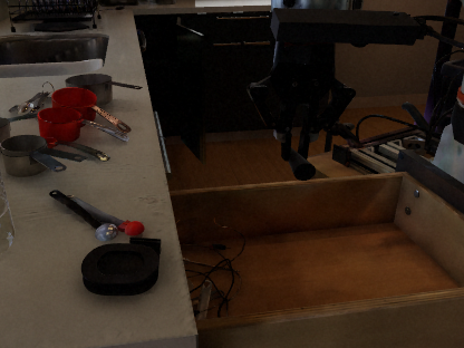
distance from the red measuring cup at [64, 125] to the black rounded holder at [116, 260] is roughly 309 mm
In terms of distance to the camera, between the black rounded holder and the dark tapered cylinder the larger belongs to the dark tapered cylinder.
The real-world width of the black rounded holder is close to 64 mm.
